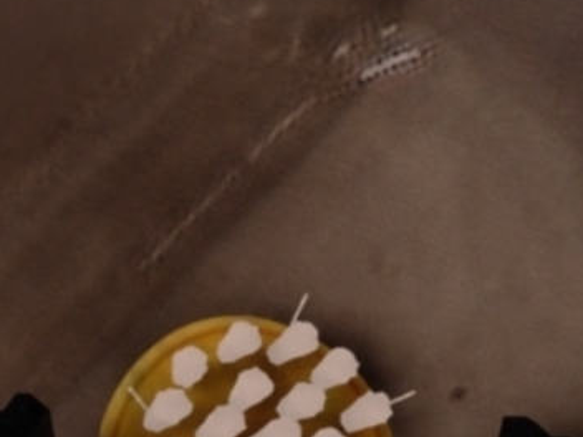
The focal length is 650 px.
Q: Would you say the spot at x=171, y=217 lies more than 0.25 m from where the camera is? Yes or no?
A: No.
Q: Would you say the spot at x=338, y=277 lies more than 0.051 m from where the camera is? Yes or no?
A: Yes.
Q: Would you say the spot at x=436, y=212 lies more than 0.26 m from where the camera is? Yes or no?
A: No.
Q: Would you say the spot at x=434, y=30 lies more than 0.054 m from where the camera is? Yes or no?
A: Yes.
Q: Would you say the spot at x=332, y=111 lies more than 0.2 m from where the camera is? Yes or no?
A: No.
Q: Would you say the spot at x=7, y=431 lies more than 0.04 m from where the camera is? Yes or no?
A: Yes.
